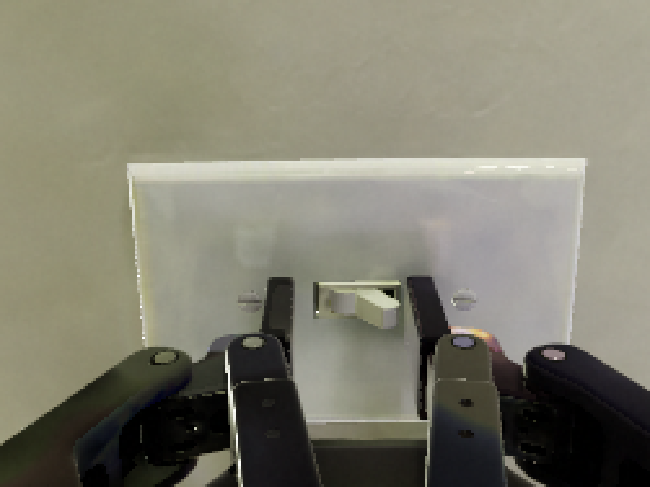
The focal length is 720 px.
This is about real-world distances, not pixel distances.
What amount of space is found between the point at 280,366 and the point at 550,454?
58 mm

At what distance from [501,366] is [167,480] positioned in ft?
0.244

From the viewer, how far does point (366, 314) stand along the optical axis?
19.9cm

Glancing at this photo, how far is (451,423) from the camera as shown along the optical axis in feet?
0.395

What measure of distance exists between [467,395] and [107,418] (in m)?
0.065

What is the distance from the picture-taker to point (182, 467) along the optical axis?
152mm

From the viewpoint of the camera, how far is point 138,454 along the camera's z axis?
157 mm

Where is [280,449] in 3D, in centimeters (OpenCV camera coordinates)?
(-0.7, 3.2, 11.4)

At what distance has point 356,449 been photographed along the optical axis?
125 millimetres

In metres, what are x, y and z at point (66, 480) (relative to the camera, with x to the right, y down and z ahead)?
(-0.040, 0.037, 0.113)

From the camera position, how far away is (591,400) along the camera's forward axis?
136 millimetres

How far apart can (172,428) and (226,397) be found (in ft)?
0.041

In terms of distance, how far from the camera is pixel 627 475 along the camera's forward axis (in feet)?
0.440

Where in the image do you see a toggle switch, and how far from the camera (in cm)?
[374,299], 19.8 cm

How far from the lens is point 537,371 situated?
14.6 centimetres
